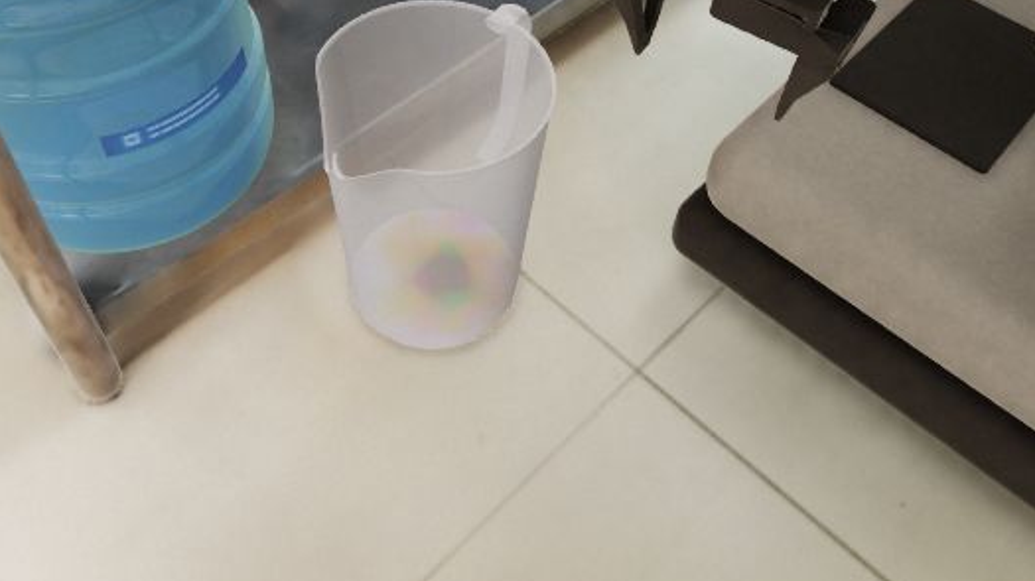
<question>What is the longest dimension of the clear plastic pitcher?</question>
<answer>305 millimetres.</answer>
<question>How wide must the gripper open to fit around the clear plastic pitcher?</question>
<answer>163 millimetres.</answer>
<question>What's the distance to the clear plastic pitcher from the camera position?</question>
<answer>892 millimetres.</answer>
